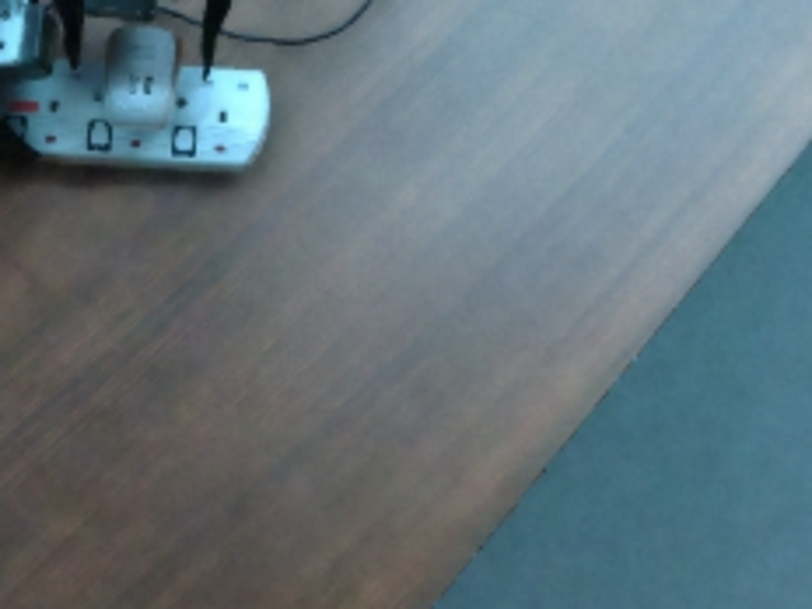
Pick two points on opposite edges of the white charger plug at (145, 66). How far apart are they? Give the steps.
Physical span ~ 6.9 cm
Opposite edges: (145, 24), (145, 128)
Span in pixels = 128 - 24 = 104 px
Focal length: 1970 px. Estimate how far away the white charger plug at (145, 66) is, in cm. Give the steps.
Distance from the camera = focal length * physical span / span in pixels = 1970 * 6.9 / 104 = 130.7 cm
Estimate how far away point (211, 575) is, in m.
1.175
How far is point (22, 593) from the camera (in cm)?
115.4
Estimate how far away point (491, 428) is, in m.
1.244
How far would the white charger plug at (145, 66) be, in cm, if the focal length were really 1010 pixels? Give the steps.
Distance from the camera = focal length * physical span / span in pixels = 1010 * 6.9 / 104 = 67.0 cm
